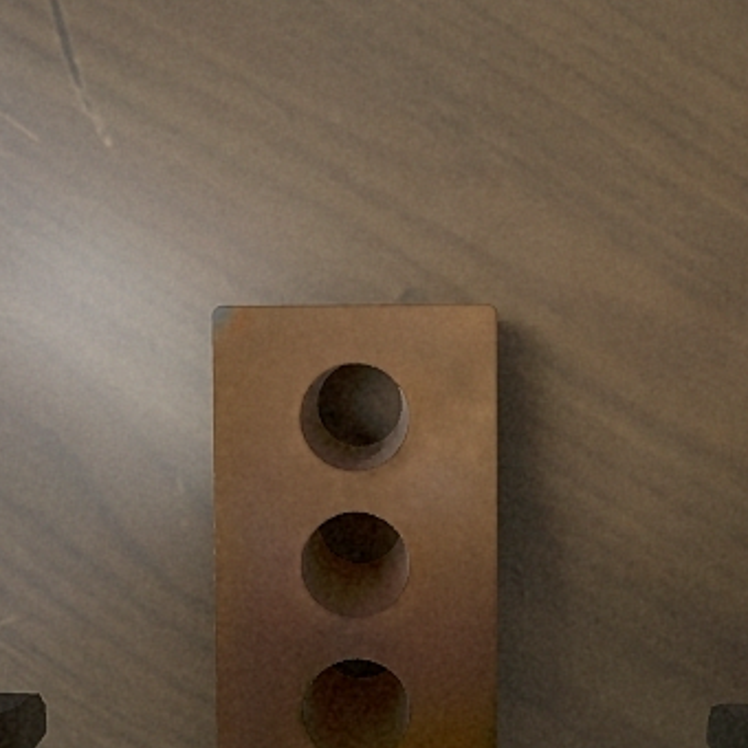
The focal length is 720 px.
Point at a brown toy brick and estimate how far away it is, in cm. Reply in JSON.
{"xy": [317, 729], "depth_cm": 14.5}
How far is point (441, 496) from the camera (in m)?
0.14
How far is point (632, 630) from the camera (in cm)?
17.7
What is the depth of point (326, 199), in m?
0.17
